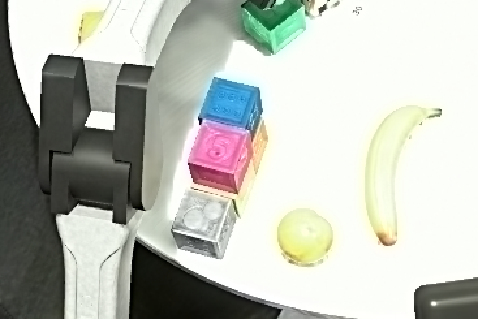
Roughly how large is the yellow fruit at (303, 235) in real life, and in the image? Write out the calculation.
True size ≈ 6.0 cm
Endpoints: (281, 219), (326, 253)
Apparent size = sqrt((326 - 281)^2 + (253 - 219)^2) = 56 px
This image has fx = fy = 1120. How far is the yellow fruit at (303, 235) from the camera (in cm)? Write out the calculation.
Distance = focal length * true size / apparent size = 1120 * 6.0 / 56 = 120.0 cm
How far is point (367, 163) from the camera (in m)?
1.24
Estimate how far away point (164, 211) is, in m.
1.29
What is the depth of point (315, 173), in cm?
128.3
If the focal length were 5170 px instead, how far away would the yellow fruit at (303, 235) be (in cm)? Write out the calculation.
Distance = focal length * true size / apparent size = 5170 * 6.0 / 56 = 553.9 cm
